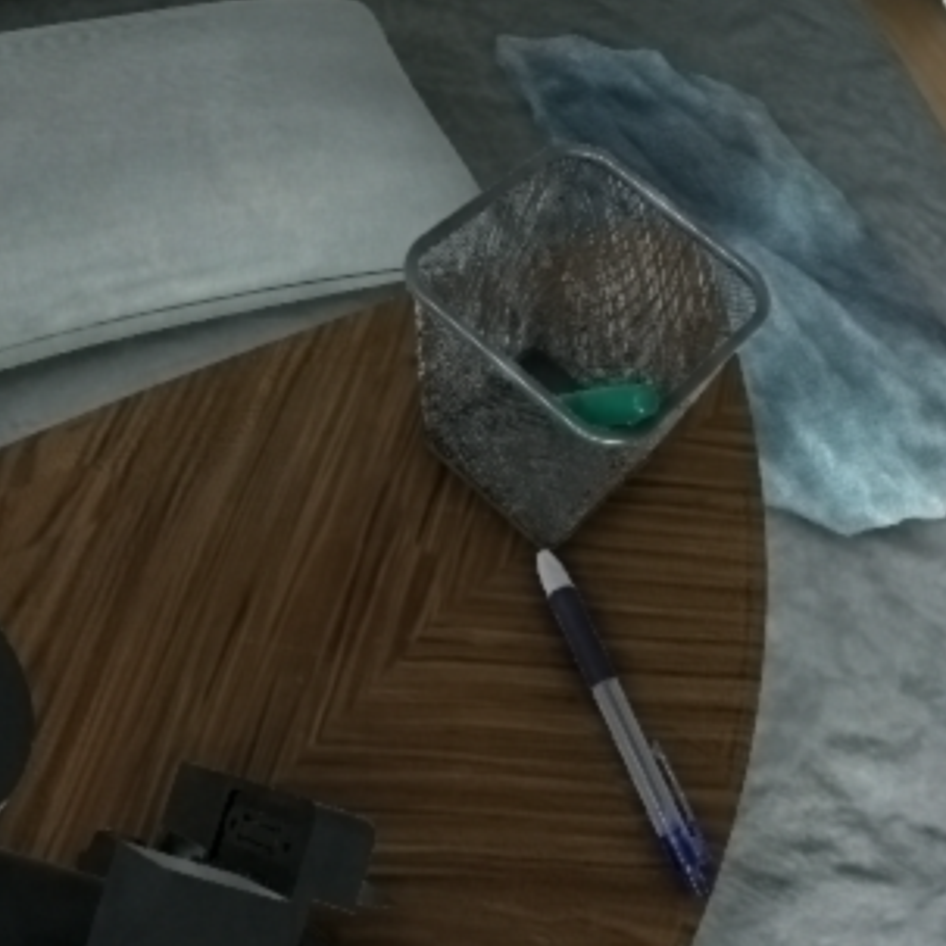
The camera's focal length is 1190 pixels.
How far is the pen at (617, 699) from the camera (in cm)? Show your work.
Physical size ≈ 13.9 cm
Endpoints: (547, 550), (707, 892)
Size in the image = √((707 − 547)² + (892 − 550)²) = 378 px
Depth = focal length × physical size / size in the image = 1190 × 13.9 / 378 = 43.8 cm
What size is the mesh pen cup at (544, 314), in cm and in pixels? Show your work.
Physical size ≈ 10.3 cm
Endpoints: (441, 221), (671, 429)
Size in the image = √((671 − 441)² + (429 − 221)²) = 310 px
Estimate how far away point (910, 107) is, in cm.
137.4
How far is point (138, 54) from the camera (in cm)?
87.5
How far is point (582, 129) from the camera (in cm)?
120.9
